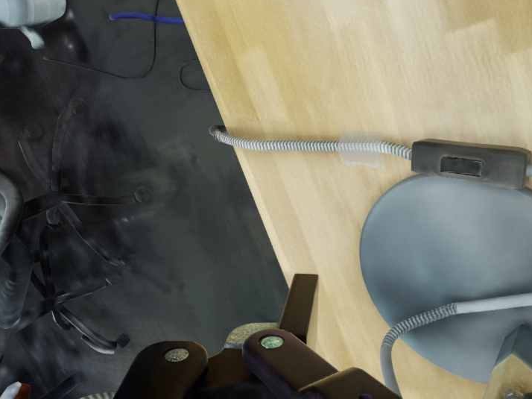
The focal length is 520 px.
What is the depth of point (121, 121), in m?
1.660
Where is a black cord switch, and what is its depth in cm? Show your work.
Position in the image: (448, 166)
Edges: (440, 164), (481, 168)
Size in pixels = sqrt((481 - 440)**2 + (168 - 164)**2) = 41 px
Real size ~ 2.1 cm
Depth = focal length * real size / size in pixels = 520 * 2.1 / 41 = 26.6 cm
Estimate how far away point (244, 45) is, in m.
0.341
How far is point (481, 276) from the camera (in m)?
0.302
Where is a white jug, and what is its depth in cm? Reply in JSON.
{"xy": [28, 7], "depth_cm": 146.3}
